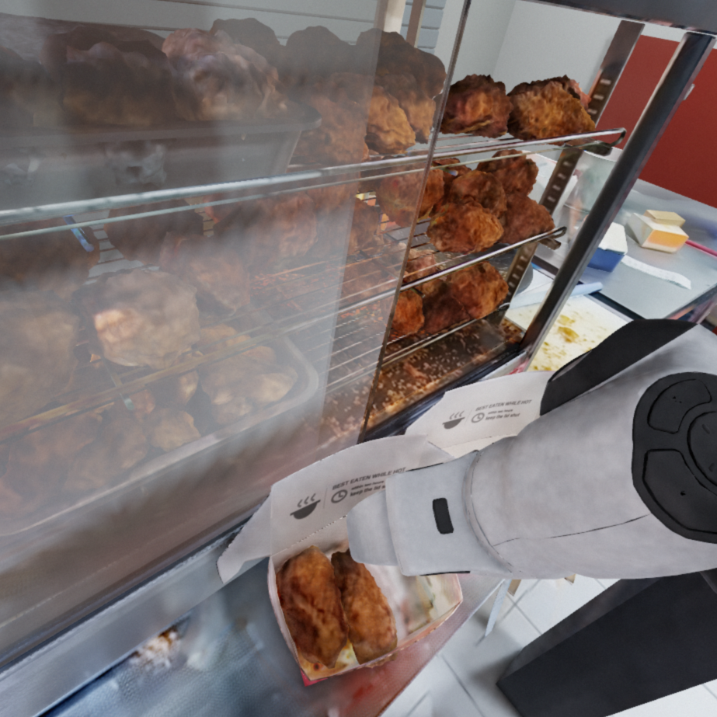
Distance of pixel x=440, y=302 from the lens? 595 millimetres
What's the camera depth reading for pixel x=708, y=365? 219 millimetres
Which of these two is further from the camera: pixel x=154, y=683, pixel x=558, y=384? pixel x=154, y=683
Does pixel x=252, y=547 appear deeper in the image than pixel x=587, y=634? no
Find the distance between pixel x=348, y=460 and the camera. 420 millimetres
Estimate, in the real 3D scene, the distance from pixel x=708, y=365 to pixel x=558, y=384. 72 millimetres
How much distance lies between pixel x=440, y=302 and pixel x=348, y=460, point to point? 278 millimetres
